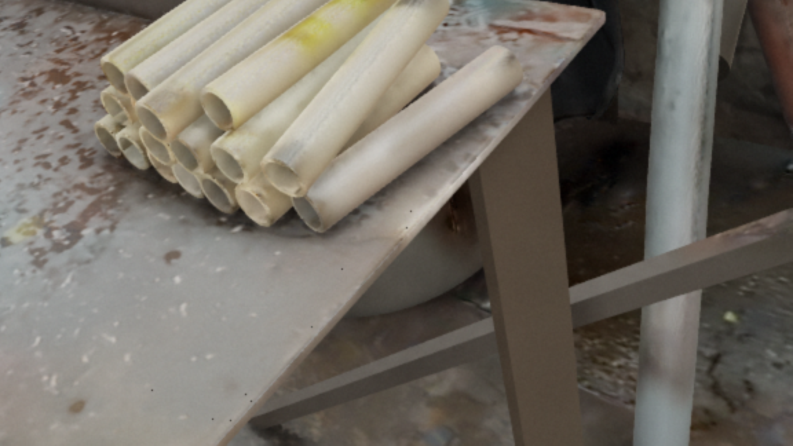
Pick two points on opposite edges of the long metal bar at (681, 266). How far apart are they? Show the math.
True size ≈ 3.4 cm
Edge pixels: (676, 249), (690, 291)
Size in pixels = √((690 - 676)² + (291 - 249)²) = 44 px
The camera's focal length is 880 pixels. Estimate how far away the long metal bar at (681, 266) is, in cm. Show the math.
Distance = focal length × true size / size in pixels = 880 × 3.4 / 44 = 68.0 cm
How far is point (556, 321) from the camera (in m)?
0.586
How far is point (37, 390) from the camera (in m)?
0.346
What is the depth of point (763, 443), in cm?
107.1
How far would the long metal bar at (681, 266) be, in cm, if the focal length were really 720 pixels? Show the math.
Distance = focal length × true size / size in pixels = 720 × 3.4 / 44 = 55.6 cm
